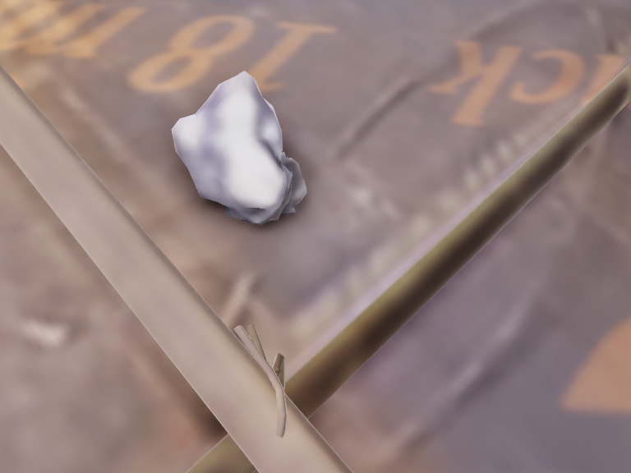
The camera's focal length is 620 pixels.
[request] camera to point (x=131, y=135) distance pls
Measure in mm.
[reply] 164
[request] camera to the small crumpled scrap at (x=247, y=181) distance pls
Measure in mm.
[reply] 144
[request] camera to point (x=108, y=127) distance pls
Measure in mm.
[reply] 165
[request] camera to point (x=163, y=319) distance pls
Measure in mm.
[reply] 106
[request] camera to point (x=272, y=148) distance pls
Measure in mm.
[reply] 148
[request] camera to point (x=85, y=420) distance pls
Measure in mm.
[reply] 121
